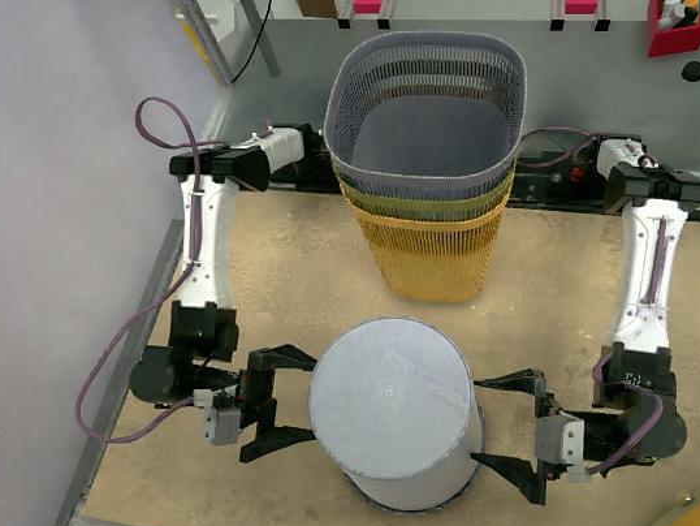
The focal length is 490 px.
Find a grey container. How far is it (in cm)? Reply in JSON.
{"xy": [452, 147], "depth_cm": 83.7}
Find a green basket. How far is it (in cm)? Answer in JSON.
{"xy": [498, 194], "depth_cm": 62.1}
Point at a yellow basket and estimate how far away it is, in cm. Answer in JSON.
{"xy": [414, 270], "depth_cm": 80.2}
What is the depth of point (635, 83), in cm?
108.9
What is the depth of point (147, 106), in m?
1.008
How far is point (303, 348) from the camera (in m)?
0.921
